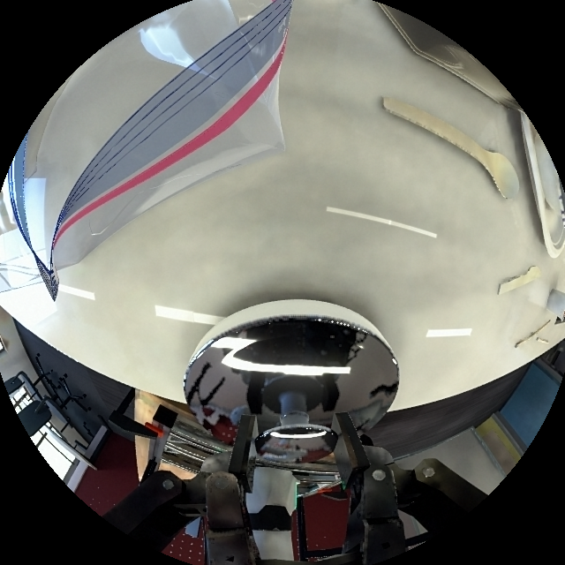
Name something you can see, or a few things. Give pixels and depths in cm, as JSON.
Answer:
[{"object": "cream spoon", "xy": [411, 115], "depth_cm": 7.2}, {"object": "shiny lid", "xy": [267, 377], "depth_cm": 8.7}]

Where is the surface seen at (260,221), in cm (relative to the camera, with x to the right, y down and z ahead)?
(-1.1, -3.0, 9.7)

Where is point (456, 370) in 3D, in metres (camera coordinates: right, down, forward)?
(0.176, 0.089, 0.139)

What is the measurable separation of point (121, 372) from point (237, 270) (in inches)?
5.97

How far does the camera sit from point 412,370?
5.22 inches

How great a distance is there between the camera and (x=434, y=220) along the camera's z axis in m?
0.097

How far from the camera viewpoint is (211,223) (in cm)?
9.7

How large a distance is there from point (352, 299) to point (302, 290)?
0.098ft

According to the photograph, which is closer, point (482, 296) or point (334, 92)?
point (334, 92)

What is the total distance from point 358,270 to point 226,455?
111mm

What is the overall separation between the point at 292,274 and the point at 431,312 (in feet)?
0.337

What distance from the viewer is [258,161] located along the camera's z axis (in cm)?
8.8

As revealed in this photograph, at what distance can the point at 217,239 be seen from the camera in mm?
100

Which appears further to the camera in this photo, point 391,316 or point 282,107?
point 391,316

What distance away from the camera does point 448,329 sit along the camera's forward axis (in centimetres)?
12.2

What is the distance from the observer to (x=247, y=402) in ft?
0.300

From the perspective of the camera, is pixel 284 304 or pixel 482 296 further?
pixel 482 296

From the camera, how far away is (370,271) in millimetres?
106
